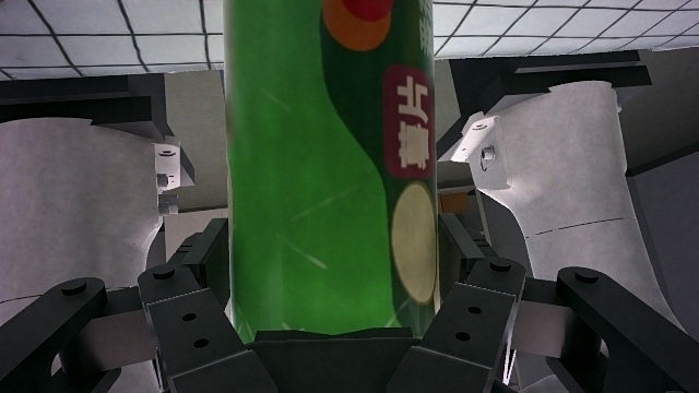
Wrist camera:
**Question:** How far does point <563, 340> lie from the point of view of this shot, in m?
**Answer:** 0.105 m

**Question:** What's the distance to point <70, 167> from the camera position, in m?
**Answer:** 0.364 m

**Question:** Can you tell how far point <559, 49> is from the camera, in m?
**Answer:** 0.404 m

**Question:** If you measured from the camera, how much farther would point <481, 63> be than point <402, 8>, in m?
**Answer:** 0.392 m

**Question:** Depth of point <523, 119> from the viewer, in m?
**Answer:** 0.465 m

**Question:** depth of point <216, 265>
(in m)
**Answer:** 0.127 m

